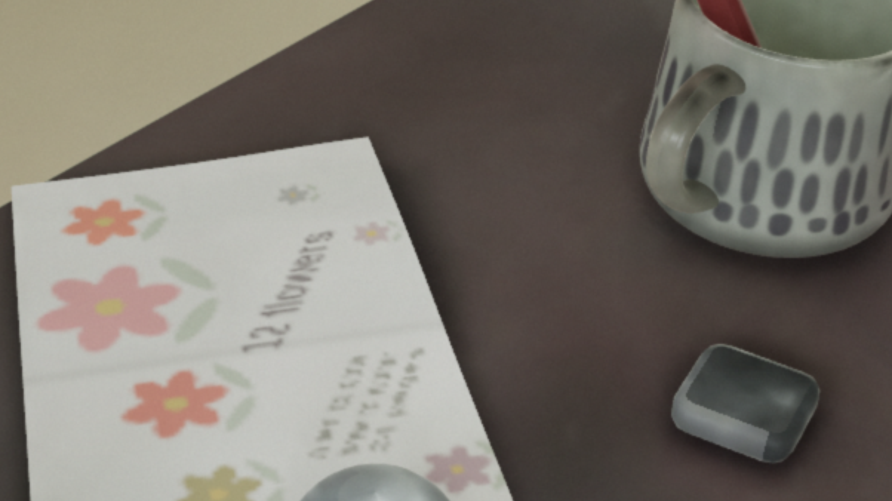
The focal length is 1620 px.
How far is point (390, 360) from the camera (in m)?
0.576
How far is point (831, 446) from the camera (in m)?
0.573
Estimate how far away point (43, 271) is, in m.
0.595
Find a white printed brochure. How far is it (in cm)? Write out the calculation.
Position in the image: (168, 446)
Edge pixels: (23, 387), (444, 327)
Apparent span = sqrt((444 - 23)^2 + (387 - 327)^2) = 425 px
Real span ≈ 14.7 cm
Distance from the camera = focal length * real span / apparent span = 1620 * 14.7 / 425 = 56.0 cm
